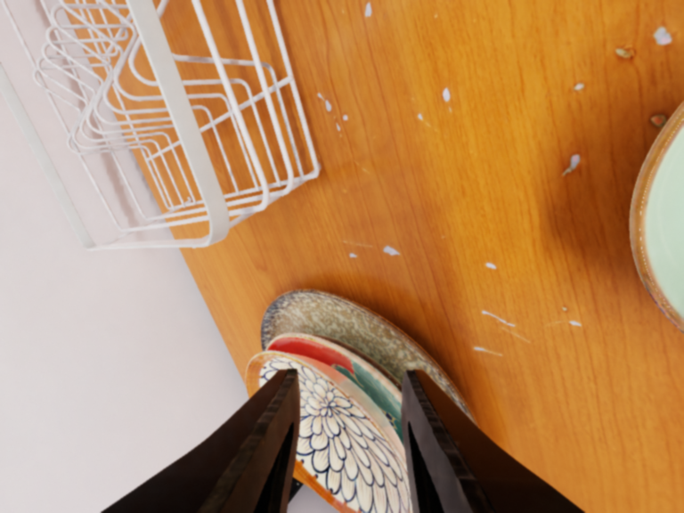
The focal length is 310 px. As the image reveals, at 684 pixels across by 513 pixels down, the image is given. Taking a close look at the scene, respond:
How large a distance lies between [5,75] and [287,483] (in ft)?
1.454

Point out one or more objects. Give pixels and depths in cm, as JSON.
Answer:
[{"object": "white wire dish rack", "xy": [158, 40], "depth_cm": 12.6}]

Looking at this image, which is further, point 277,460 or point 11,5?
point 11,5

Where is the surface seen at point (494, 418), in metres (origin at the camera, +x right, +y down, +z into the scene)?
(0.117, 0.124, 0.240)

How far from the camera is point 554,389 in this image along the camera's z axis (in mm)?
201

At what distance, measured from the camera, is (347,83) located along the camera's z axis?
0.674ft

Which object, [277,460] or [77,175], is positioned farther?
[77,175]

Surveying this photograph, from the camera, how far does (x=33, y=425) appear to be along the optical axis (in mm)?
375

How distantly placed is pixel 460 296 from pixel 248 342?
1.148ft

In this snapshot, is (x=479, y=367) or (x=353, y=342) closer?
(x=479, y=367)

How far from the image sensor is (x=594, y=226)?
155mm

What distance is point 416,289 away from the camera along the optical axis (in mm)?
237

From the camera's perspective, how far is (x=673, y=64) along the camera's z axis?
0.120 meters

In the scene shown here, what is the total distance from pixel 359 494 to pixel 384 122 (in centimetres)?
35.2

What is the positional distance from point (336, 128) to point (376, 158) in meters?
0.038

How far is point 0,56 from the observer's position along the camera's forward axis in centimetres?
37.0

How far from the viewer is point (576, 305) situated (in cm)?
17.4

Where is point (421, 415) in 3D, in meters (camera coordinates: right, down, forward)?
(0.017, 0.033, 0.066)
